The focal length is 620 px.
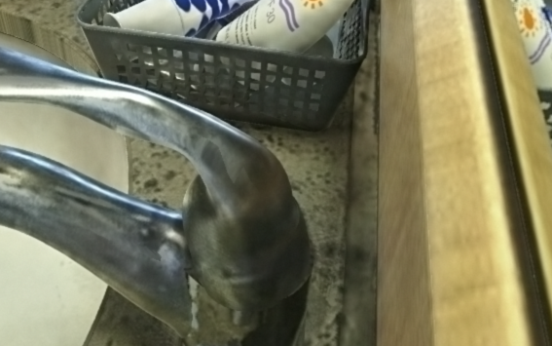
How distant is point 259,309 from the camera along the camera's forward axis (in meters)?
0.218

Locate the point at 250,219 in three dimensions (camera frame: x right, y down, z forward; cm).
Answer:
(-0.8, 1.5, 19.6)

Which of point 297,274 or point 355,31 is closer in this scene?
point 297,274

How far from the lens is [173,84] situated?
1.114 feet

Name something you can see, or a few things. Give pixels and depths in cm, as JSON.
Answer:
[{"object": "toiletry basket", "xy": [326, 95], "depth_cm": 32.9}, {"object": "faucet", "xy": [244, 198], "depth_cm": 19.3}]

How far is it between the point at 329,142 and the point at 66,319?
0.727 ft

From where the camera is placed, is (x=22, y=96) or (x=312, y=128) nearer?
(x=22, y=96)

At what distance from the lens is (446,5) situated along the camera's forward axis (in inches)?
7.55

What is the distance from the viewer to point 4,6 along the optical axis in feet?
1.388

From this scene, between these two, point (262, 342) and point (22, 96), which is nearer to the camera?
point (22, 96)

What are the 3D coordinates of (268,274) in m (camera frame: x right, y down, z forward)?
(-0.003, 0.034, 0.209)

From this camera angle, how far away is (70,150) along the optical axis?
0.460 m

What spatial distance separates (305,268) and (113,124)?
87 mm

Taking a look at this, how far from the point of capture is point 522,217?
0.415 feet

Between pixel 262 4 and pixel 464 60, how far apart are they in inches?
6.76

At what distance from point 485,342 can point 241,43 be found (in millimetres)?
237

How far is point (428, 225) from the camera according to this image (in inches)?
5.31

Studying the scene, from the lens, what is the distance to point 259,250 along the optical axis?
20.5 cm
